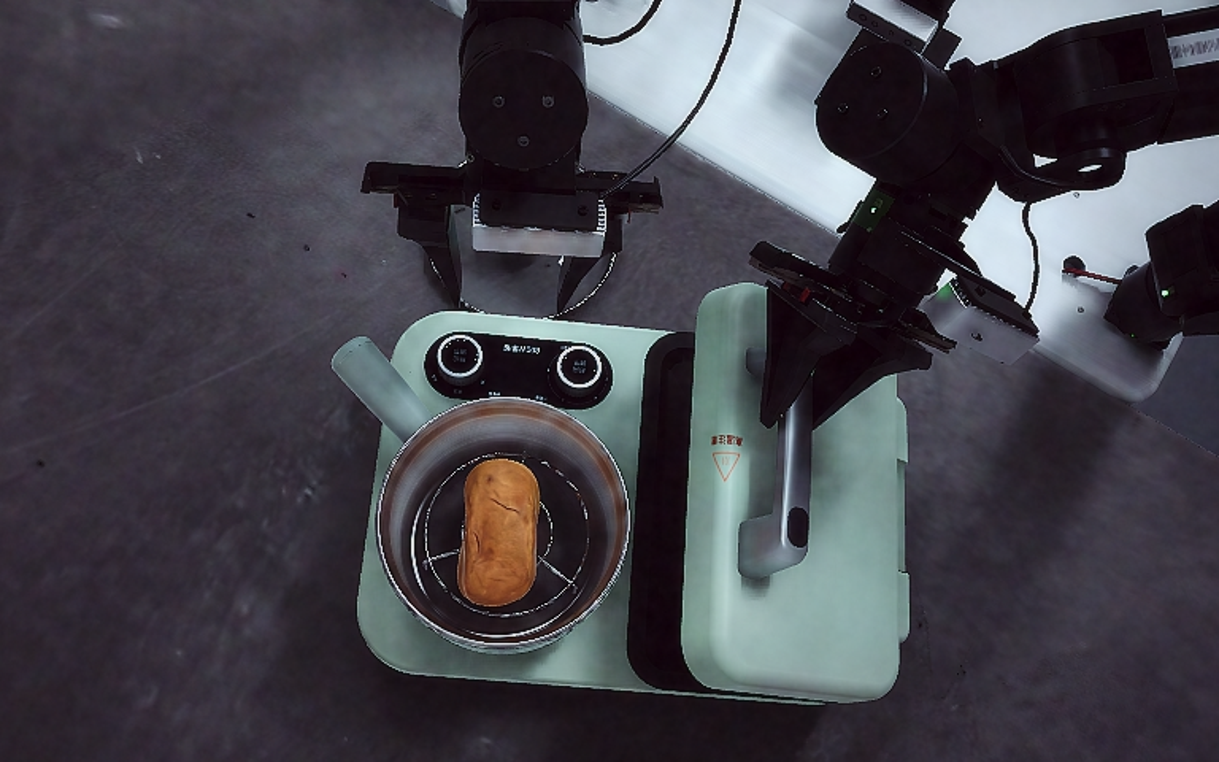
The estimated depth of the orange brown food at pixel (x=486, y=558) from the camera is 26.8 inches.
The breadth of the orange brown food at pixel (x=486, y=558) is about 1.8 inches.
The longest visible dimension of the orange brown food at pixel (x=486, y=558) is 3.6 inches.
